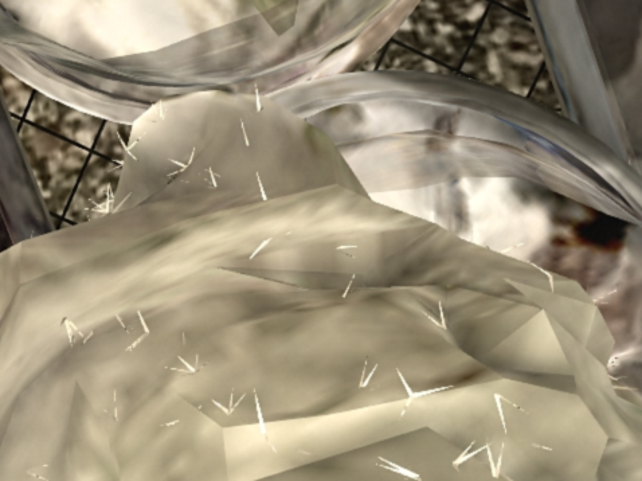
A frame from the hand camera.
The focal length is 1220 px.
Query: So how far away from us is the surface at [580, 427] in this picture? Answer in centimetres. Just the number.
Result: 8.0
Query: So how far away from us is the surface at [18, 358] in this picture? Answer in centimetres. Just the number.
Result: 8.8
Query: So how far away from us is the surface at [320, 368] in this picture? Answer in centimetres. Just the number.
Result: 8.3
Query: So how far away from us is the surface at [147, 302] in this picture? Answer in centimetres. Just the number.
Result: 9.2
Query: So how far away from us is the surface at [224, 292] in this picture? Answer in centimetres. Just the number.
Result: 9.3
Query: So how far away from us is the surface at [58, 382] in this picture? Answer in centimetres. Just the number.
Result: 9.3
